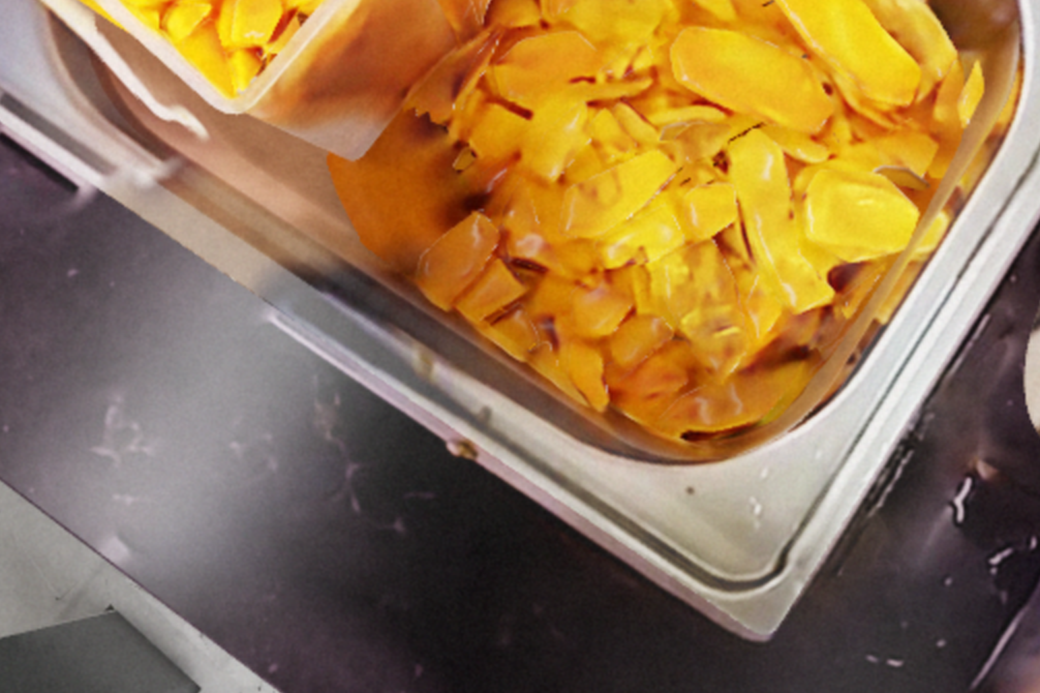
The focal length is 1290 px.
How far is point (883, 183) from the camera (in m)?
0.62
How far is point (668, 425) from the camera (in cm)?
64.8
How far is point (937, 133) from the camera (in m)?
0.67
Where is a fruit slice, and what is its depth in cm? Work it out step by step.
Location: (836, 23)
Endpoints: (816, 53), (870, 10)
Size in the image = √((870 − 816)² + (53 − 10)²) = 69 px
Real size ≈ 3.6 cm
Distance from the camera = focal length × real size ÷ size in the image = 1290 × 3.6 ÷ 69 = 67.3 cm
